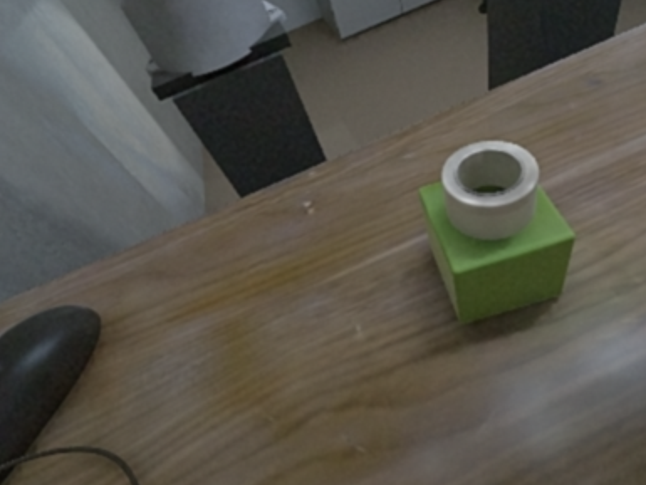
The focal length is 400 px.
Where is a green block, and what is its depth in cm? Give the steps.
Location: (519, 262)
Edge pixels: (434, 257), (563, 219)
Span in pixels = sqrt((563 - 434)^2 + (257 - 219)^2) = 134 px
Real span ≈ 6.3 cm
Distance from the camera = focal length * real span / span in pixels = 400 * 6.3 / 134 = 18.8 cm
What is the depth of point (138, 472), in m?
0.198
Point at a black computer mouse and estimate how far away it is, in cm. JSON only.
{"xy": [44, 361], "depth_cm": 22.5}
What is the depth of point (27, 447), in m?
0.217
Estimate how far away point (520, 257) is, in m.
0.170
